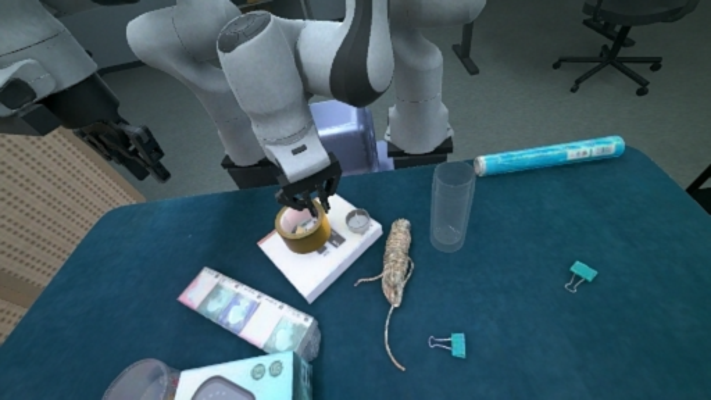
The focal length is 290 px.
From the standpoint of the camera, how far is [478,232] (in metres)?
0.577

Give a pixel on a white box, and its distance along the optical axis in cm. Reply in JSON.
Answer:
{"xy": [314, 270], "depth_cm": 54.8}

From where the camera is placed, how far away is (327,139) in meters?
0.872

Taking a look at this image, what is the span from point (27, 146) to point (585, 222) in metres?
1.594

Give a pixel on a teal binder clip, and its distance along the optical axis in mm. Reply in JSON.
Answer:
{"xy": [458, 340], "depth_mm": 444}

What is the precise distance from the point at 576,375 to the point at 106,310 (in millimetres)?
864

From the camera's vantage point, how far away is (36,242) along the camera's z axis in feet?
3.213

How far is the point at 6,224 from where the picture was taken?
90.7cm

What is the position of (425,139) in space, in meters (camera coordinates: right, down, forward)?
(0.177, -0.153, 0.722)

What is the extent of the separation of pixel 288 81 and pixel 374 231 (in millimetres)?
337

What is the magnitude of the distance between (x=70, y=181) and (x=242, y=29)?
1.201 m

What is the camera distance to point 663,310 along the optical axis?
43.5 centimetres

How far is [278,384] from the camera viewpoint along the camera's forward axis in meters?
0.373

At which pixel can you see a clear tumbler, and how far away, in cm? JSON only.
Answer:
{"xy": [445, 227], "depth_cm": 49.9}

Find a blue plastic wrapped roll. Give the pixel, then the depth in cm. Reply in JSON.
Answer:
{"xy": [539, 154], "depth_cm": 63.1}

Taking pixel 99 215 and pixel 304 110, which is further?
pixel 99 215

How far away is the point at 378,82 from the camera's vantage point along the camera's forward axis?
0.357 meters

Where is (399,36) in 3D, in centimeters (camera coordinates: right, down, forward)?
(8.8, -32.7, 57.2)

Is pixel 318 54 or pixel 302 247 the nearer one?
pixel 318 54

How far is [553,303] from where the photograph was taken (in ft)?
1.532

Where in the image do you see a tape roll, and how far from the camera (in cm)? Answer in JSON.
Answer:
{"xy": [321, 236], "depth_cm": 56.0}

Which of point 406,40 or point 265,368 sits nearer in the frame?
point 265,368
